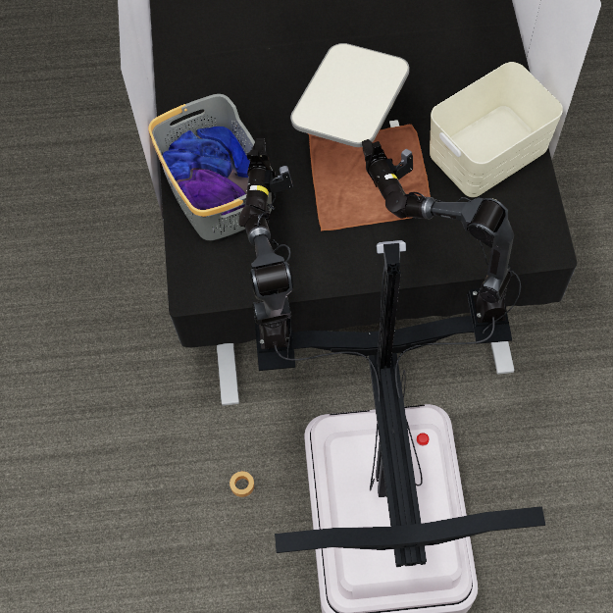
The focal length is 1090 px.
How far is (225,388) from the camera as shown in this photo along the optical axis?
3.783 meters

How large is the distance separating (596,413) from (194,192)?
160.0 cm

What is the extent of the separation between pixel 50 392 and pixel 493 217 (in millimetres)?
1843

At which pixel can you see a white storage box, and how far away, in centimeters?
(507, 125), 338.0 centimeters

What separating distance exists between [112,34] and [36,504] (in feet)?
6.594

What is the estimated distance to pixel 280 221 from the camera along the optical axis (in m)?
3.243

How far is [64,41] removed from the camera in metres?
4.541

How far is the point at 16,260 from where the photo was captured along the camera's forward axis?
407.0cm

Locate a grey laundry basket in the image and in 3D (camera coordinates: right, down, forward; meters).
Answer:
(208, 218), at (-0.277, -0.249, 3.082)

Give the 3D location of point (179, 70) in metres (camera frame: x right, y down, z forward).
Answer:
(-0.405, -0.756, 3.510)

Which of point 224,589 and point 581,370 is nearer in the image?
point 224,589

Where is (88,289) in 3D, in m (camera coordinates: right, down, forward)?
(-0.798, -0.061, 4.006)

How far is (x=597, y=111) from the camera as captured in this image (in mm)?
4323

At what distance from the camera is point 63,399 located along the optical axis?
3809 millimetres

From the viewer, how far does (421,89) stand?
11.332ft

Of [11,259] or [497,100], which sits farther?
[11,259]

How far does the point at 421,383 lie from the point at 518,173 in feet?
2.873

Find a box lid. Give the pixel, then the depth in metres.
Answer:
(361, 88), 3.085 metres

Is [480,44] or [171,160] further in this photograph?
[480,44]

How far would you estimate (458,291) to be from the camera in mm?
3189
